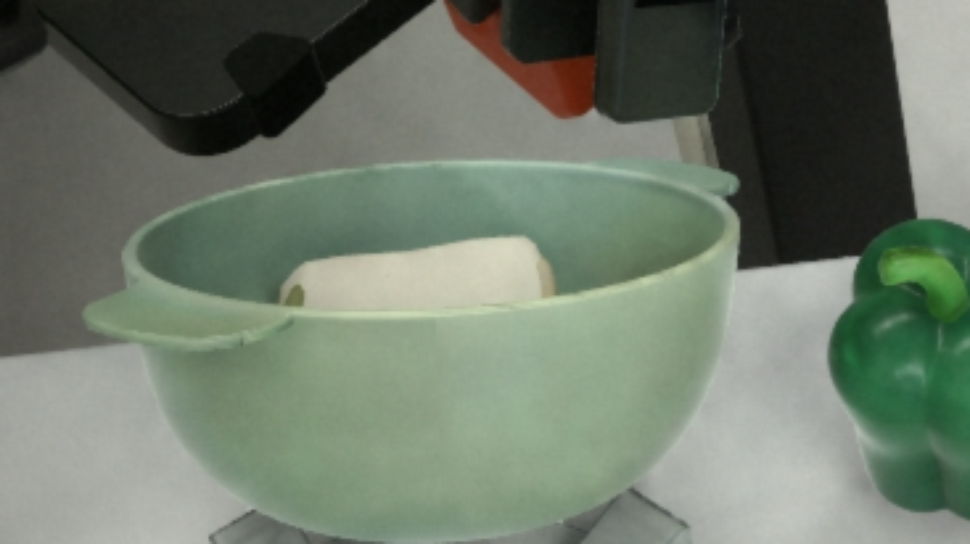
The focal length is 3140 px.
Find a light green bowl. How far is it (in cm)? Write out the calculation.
Pixel: (239, 360)
Endpoints: (140, 351), (721, 351)
Size in the image = 721 - 140 = 581 px
True size ≈ 10.8 cm
Distance = focal length * true size / size in the image = 3140 * 10.8 / 581 = 58.4 cm
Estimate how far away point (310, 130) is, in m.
1.883
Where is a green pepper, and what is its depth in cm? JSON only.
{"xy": [968, 352], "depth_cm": 59.7}
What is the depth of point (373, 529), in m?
0.583
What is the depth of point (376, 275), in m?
0.643
